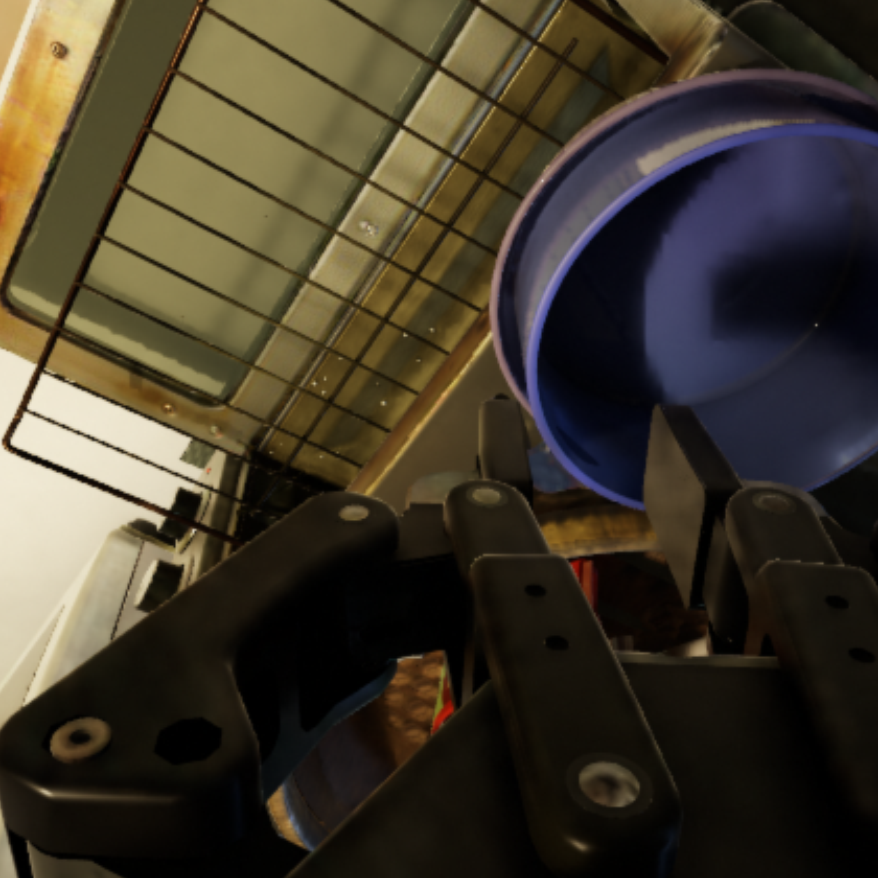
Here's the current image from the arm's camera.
### How far does the hand need to go straight ahead to be even with the purple bowl @ 876,116, in centimetres? Tell me briefly.
About 6.2 centimeters along the axis.

### How far does the hand need to go straight ahead to be even with point 770,178, in centimetres? Tell me briefly.
About 8.7 centimeters along the axis.

### How far does the hand need to go straight ahead to be even with point 440,339, in centimetres? Tell me briefly.
About 32.8 centimeters along the axis.

### which direction should the robot hand go, and how much, to face the purple bowl @ 876,116 straight on
Report lengths in centimetres. Tell me briefly.
The move is 7.4 centimeters right and 5.7 centimeters up.

### Relative to the claw's center line in the wrist camera, how far up or down is point 770,178, in centimetres? Tell me briefly.
Target offset 3.9 centimeters up.

### How far should you strafe to line up with point 770,178, in centimetres? Tell me briefly.
About 6.0 centimeters right, I think.

